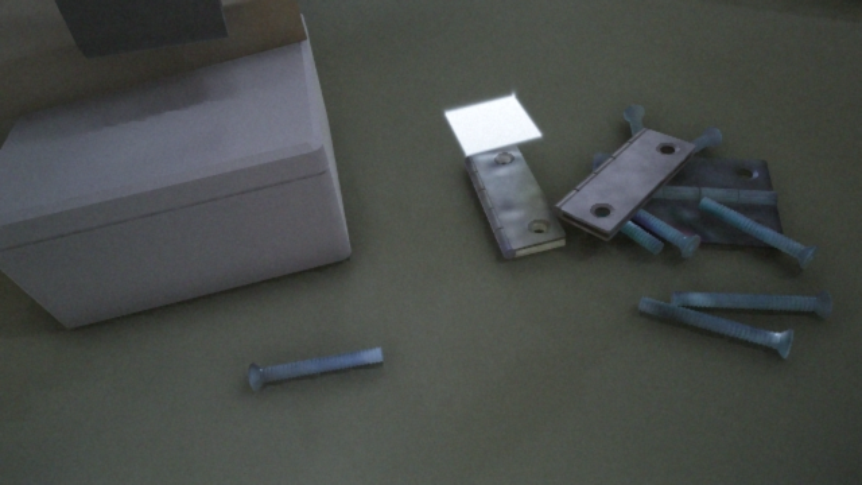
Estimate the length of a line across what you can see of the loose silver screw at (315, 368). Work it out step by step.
Actual size: about 3.3 cm
Endpoints: (249, 377), (383, 360)
Apparent size = sqrt((383 - 249)^2 + (377 - 360)^2) = 135 px
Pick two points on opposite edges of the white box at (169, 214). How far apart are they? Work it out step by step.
Actual size: about 6.6 cm
Endpoints: (137, 85), (191, 298)
Apparent size = sqrt((191 - 137)^2 + (298 - 85)^2) = 220 px
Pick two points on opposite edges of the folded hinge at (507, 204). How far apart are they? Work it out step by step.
Actual size: about 1.8 cm
Endpoints: (486, 213), (541, 190)
Apparent size = sqrt((541 - 486)^2 + (213 - 190)^2) = 60 px
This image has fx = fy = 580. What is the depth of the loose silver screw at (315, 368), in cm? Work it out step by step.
Depth = focal length * actual size / apparent size = 580 * 3.3 / 135 = 14.2 cm
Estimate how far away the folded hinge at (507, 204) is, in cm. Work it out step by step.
Depth = focal length * actual size / apparent size = 580 * 1.8 / 60 = 17.4 cm
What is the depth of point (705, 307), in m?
0.144
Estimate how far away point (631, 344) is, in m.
0.140
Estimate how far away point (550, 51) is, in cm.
24.5
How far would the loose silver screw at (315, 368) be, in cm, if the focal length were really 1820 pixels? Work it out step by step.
Depth = focal length * actual size / apparent size = 1820 * 3.3 / 135 = 44.5 cm
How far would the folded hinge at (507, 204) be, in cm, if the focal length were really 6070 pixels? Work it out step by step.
Depth = focal length * actual size / apparent size = 6070 * 1.8 / 60 = 182.1 cm
